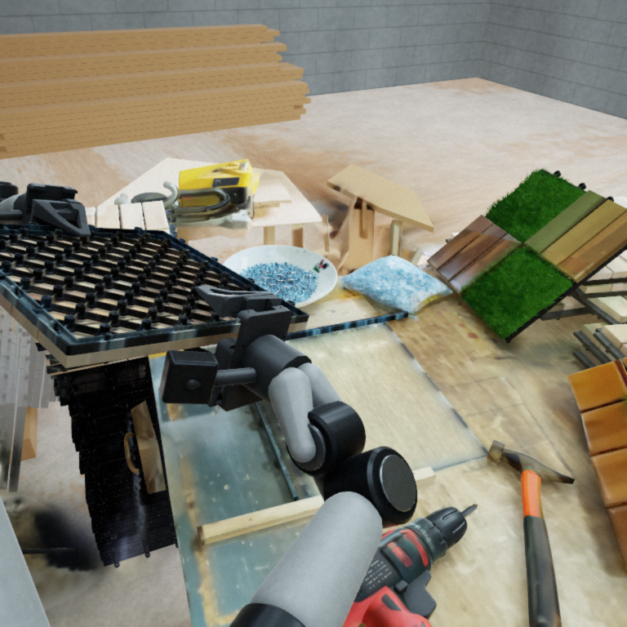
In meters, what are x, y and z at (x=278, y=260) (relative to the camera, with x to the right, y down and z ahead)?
(-0.072, -0.110, 1.155)

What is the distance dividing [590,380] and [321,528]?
574 millimetres

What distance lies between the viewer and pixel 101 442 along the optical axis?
1.219 metres

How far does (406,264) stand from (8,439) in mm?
1075

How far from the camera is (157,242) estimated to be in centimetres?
82.6

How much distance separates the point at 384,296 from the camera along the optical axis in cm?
105.4

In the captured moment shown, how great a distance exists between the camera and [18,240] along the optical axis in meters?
0.658

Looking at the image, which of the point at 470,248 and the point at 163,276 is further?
the point at 470,248

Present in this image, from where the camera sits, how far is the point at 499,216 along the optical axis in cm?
114.0

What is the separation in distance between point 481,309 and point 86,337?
728mm

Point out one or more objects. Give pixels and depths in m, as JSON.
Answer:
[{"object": "checkered deck tile", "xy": [544, 225], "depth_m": 1.045}]

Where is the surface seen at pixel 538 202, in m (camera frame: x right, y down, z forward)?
(0.440, -0.218, 1.095)

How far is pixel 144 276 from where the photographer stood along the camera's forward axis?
0.655 m

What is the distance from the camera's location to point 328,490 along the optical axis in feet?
1.550

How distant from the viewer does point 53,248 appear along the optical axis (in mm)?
665

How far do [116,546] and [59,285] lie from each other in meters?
1.048

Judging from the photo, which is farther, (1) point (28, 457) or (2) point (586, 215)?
(1) point (28, 457)

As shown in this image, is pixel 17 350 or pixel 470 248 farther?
pixel 17 350
